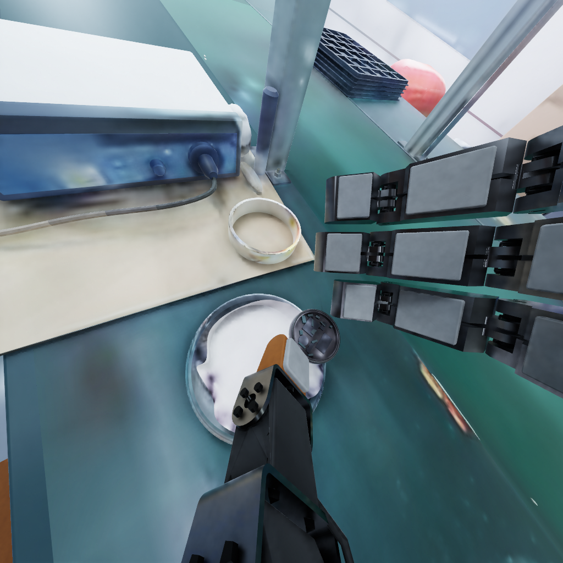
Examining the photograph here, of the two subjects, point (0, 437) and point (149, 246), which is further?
point (0, 437)

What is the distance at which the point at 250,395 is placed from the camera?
84 millimetres

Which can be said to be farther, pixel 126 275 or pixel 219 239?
pixel 219 239

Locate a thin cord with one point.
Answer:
(31,227)

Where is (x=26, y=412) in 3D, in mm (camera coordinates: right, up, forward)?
(-170, -87, 123)

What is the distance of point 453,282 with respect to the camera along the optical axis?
100mm

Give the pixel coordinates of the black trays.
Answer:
(334, 48)

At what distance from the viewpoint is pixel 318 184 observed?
0.322 meters

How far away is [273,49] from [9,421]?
388mm

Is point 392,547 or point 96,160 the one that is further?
point 96,160

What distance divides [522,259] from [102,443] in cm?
26.5

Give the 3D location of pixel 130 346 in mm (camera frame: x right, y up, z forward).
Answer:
(-125, -54, 153)

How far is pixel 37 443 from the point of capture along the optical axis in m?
0.118

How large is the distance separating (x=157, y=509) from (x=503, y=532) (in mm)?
285

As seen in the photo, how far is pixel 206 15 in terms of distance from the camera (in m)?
0.565

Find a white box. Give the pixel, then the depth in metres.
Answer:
(123, 124), 0.165 metres

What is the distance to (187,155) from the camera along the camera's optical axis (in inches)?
8.28

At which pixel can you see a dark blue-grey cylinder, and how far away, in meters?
(266, 106), 0.212 meters

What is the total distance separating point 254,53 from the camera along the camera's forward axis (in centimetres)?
52.7

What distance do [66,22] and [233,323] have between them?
660 millimetres

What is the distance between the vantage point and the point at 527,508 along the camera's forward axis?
0.570ft
